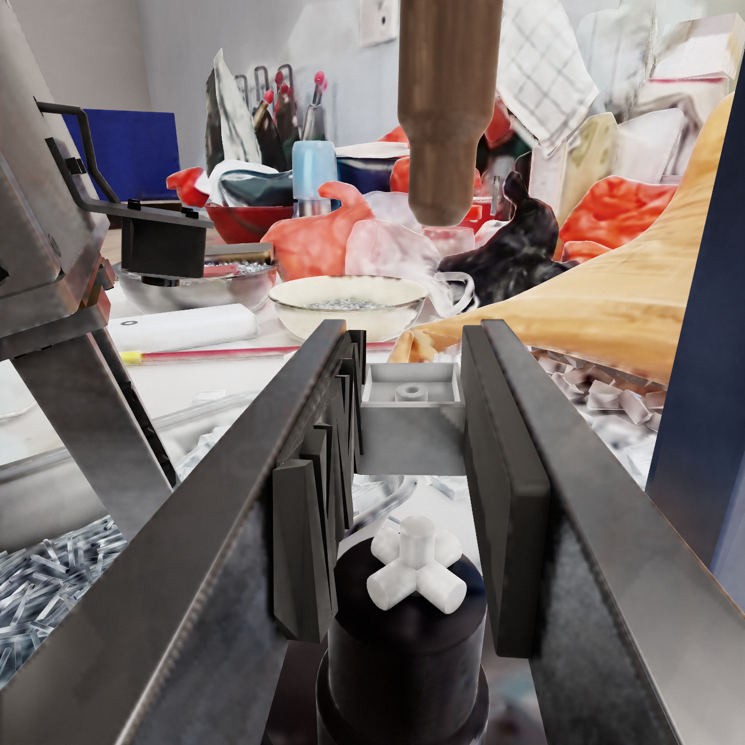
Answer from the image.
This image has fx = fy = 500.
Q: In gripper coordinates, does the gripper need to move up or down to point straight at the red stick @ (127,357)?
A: Down
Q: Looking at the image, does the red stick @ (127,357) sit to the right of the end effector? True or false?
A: False
